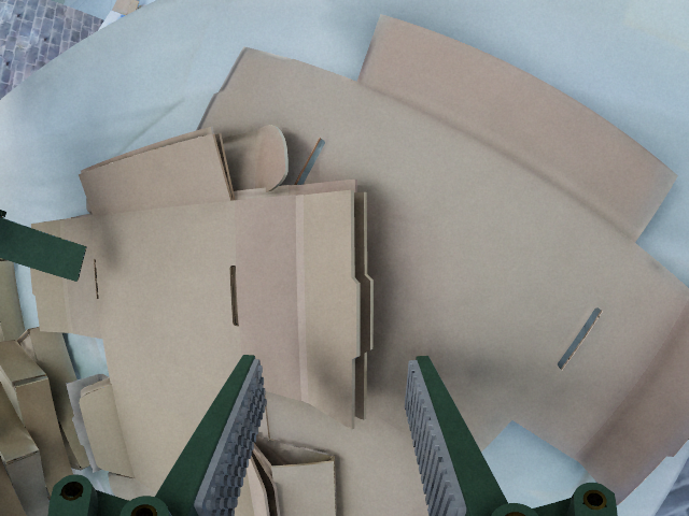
Can you tell how much farther the camera is from pixel (x=163, y=375) than from pixel (x=497, y=307) (centimetres)? Just the number. 6.3
Which of pixel (x=207, y=454) or pixel (x=631, y=272) is the shorter distance from the camera? pixel (x=207, y=454)
Quick one: depth of pixel (x=381, y=258) (centimetres)? Just the number. 15.5
Estimate the camera's range to pixel (x=502, y=181). (in centimetres) Just the number. 13.4
Camera distance of pixel (x=419, y=325) (centimetres)? Just the number. 15.1
distance from pixel (x=419, y=325) to pixel (x=381, y=258) (centimetres)? Just the number. 3.4
